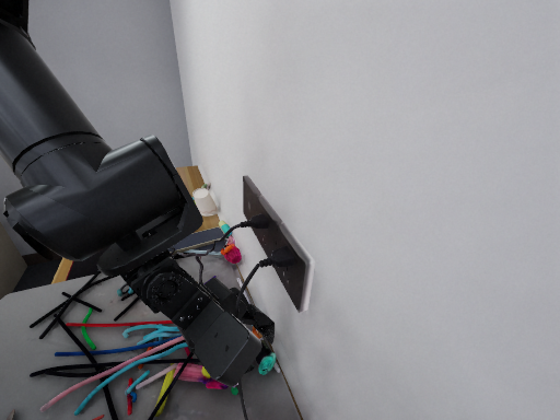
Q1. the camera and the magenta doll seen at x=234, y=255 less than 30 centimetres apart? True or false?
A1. False.

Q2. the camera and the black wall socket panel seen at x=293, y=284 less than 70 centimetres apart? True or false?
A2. True.

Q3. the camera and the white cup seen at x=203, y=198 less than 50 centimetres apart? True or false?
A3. False.

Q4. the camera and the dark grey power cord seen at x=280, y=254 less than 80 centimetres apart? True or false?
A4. True.

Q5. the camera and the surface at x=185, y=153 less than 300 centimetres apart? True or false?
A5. True.

